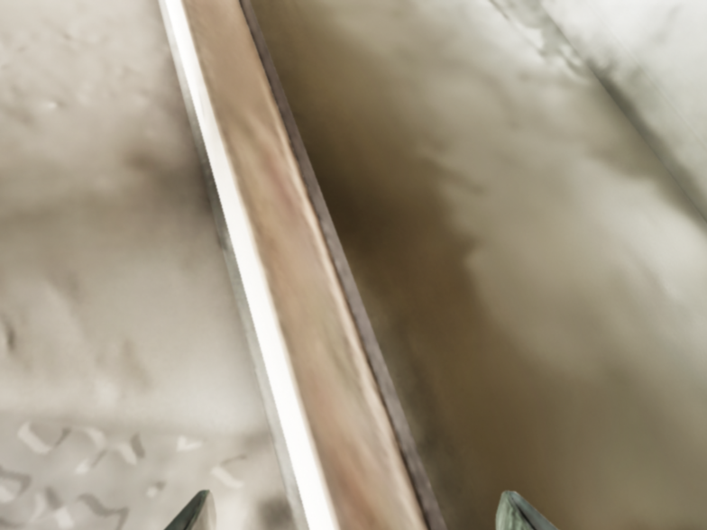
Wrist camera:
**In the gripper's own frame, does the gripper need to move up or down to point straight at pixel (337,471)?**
down

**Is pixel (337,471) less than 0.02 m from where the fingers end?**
Nope

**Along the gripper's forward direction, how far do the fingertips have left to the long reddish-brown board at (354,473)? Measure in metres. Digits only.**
0.029

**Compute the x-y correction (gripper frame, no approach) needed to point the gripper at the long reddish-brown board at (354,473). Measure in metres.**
right by 0.002 / down by 0.020

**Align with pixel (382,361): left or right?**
right

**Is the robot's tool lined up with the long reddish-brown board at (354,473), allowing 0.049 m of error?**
Yep

